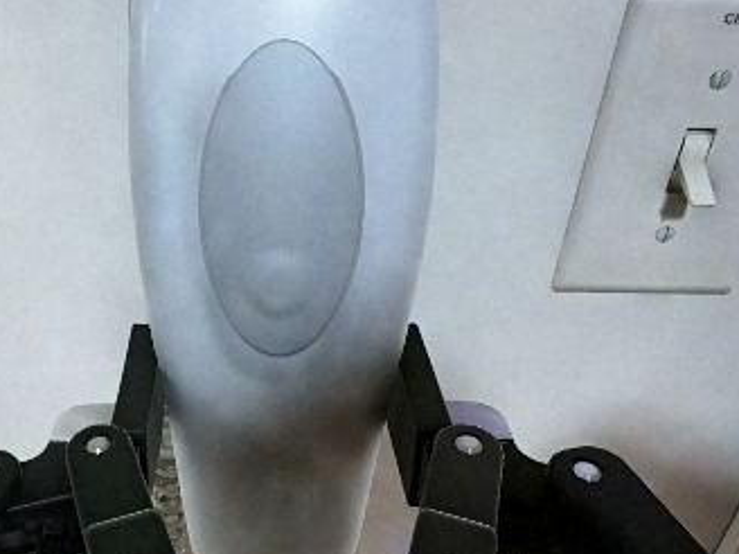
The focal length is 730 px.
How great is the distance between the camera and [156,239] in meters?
0.13

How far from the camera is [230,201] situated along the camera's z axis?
0.395 ft

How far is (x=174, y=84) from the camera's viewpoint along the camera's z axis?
0.12 meters

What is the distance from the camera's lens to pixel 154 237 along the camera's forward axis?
12.8cm

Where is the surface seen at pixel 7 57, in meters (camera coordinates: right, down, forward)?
(-0.122, -0.075, 0.229)

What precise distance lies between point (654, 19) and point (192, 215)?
0.19m

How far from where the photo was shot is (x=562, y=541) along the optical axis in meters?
0.14

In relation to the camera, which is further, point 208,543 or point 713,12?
point 713,12

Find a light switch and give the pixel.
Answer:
(731,82)

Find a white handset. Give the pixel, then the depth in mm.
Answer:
[291,34], 115 mm

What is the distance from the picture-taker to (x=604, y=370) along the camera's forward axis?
337mm

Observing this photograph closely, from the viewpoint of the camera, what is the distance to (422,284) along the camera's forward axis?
0.30m

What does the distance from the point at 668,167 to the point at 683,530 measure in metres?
0.18

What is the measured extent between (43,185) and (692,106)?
22.9 cm

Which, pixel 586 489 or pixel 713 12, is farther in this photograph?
pixel 713 12

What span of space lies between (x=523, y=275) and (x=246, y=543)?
0.540 feet

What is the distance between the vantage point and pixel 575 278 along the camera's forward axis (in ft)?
0.99

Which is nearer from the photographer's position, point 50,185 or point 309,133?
point 309,133

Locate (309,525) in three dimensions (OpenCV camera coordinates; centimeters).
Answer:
(-1.5, 6.0, 17.9)
